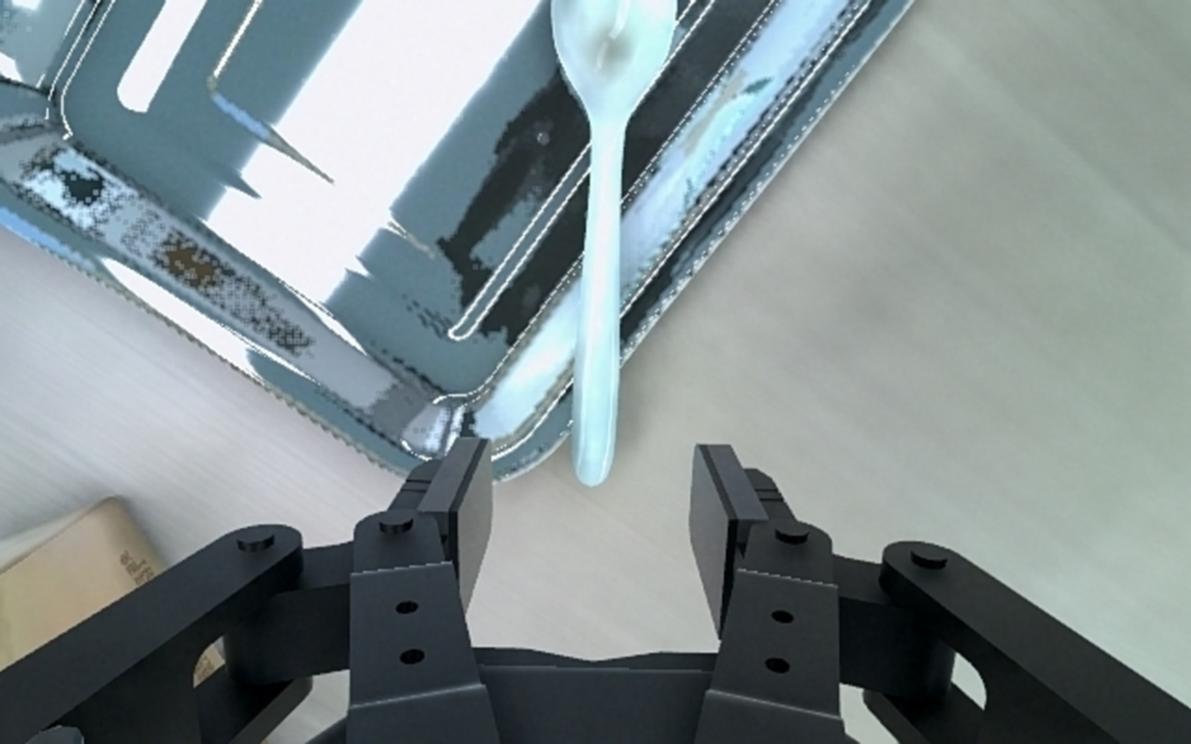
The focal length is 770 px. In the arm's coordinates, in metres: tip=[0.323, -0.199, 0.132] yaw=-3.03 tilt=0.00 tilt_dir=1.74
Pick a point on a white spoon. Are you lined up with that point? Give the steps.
White spoon: at (598, 30)
Going straight down, the gripper lands at: (592, 410)
Gap right in the picture ≈ -0.001 m
Gap up in the picture ≈ 0.097 m
Picture right, in the arm's axes = (cos(yaw), sin(yaw)) = (cos(-3.03), sin(-3.03)) = (-0.994, -0.111)
Picture up, in the arm's axes = (-sin(yaw), cos(yaw)) = (0.111, -0.994)
Move = gap right · picture right + gap up · picture up = -0.001 · (-0.994, -0.111) + 0.097 · (0.111, -0.994) = (0.012, -0.096) m
Target = tip + move = (0.323, -0.199) + (0.012, -0.096) = (0.335, -0.295) m
Length of the move = √(0.012² + (-0.096)²) = 0.097 m
Lined up (within 0.02 m)? 0.097 ≥ 0.02, so no
